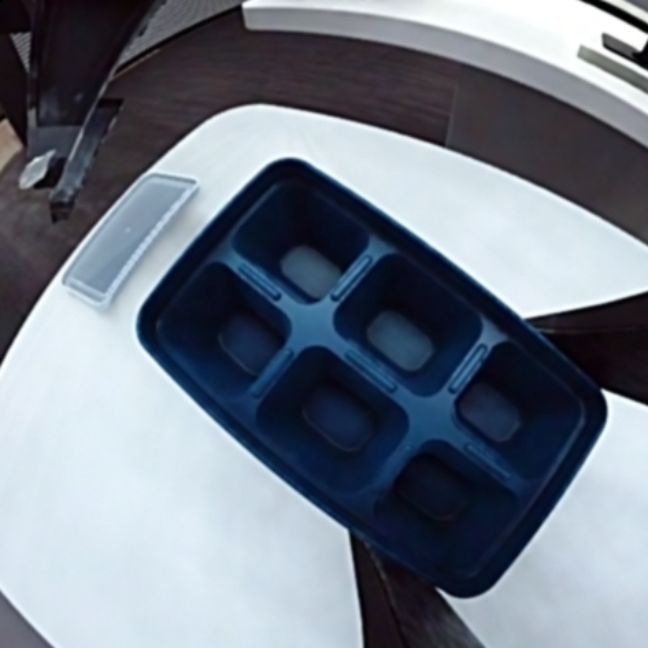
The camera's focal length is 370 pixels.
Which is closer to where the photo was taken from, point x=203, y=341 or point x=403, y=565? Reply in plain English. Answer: The closer one is point x=403, y=565.
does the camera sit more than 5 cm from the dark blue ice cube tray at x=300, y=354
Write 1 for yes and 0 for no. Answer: 1
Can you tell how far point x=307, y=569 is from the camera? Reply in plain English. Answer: Roughly 13.6 cm from the viewpoint.
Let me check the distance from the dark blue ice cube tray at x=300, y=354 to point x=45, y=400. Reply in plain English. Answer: Approximately 21.1 cm.
